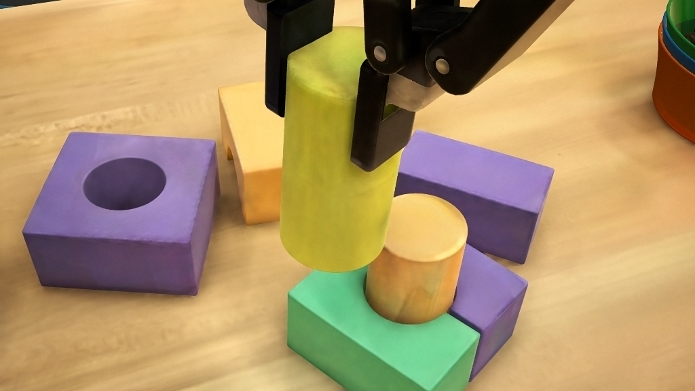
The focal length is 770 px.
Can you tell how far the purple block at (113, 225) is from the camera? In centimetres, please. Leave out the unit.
35.3
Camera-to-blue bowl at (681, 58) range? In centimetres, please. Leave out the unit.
45.4
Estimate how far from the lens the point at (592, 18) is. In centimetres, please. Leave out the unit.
59.3
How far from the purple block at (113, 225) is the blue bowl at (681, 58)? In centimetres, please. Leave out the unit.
33.4
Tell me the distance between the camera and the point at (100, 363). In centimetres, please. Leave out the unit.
34.4
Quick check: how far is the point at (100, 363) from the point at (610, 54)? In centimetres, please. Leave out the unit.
40.7
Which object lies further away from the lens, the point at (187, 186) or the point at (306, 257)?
point at (187, 186)
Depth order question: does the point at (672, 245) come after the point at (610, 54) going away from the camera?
nope
